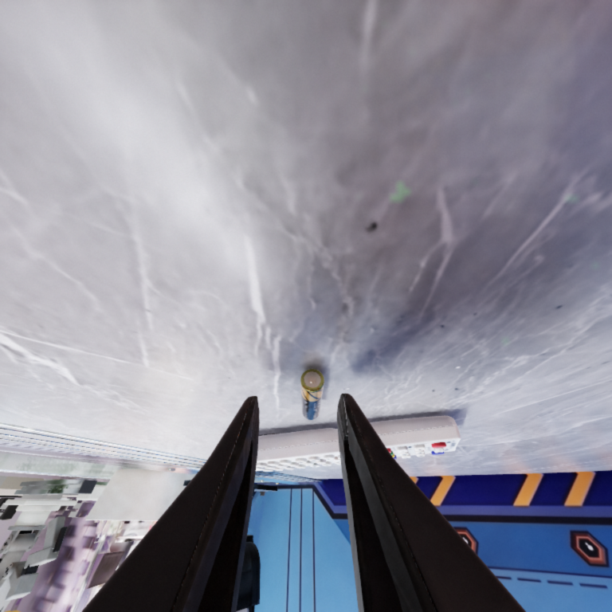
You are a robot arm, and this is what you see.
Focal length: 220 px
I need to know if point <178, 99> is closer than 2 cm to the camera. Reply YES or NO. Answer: NO
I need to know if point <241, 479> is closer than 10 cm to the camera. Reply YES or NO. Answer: YES
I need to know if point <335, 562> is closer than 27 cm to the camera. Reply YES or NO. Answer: NO
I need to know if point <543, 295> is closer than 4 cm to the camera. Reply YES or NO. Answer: NO
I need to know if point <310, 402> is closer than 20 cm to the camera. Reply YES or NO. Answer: YES
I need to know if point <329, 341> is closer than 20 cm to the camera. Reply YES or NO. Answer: YES
